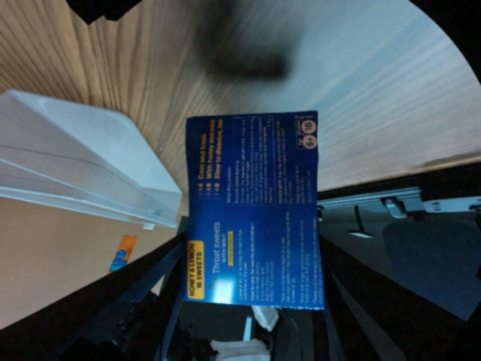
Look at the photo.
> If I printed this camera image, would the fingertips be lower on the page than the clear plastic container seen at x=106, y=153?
Yes.
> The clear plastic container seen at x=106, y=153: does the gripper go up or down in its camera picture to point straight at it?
In the picture, up.
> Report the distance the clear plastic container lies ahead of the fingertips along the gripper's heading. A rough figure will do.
About 5 centimeters.
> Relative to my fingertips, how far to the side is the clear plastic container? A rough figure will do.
Close to 14 centimeters to the left.
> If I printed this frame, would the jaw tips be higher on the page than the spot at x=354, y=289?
Yes.
